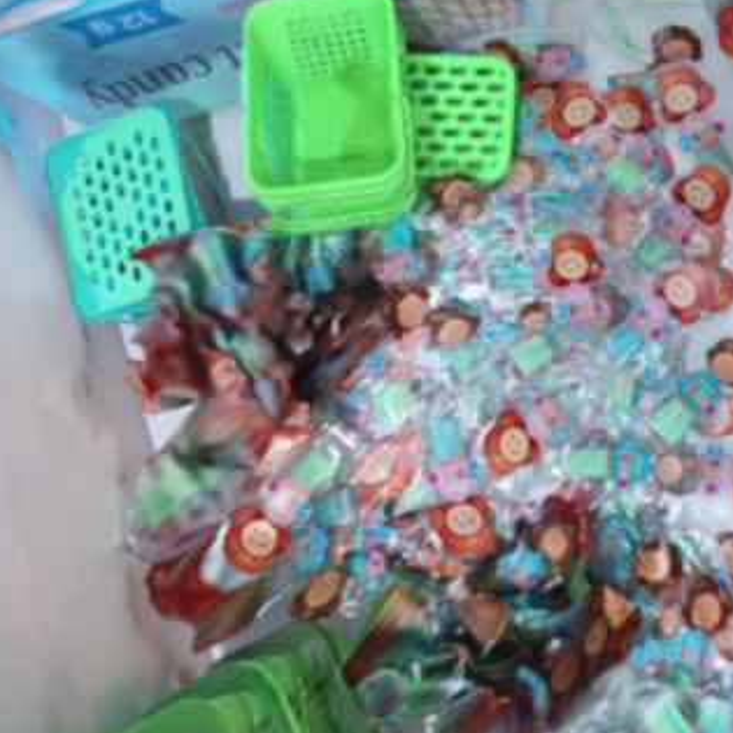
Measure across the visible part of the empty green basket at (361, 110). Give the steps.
Physical size ≈ 14.1 cm
Edge pixels: (242, 105), (400, 93)
Apparent size = √((400 − 242)² + (105 − 93)²) = 158 px
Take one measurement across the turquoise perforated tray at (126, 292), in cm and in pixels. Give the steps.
Physical size ≈ 19.6 cm
Edge pixels: (105, 121), (141, 299)
Apparent size = √((141 − 105)² + (299 − 121)²) = 182 px
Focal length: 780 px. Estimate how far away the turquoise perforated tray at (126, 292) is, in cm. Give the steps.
Depth = focal length × physical size / apparent size = 780 × 19.6 / 182 = 84.0 cm
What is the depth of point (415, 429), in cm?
74.0
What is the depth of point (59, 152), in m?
0.820
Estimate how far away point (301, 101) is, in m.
0.794
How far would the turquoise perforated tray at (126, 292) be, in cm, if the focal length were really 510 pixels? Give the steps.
Depth = focal length × physical size / apparent size = 510 × 19.6 / 182 = 54.9 cm
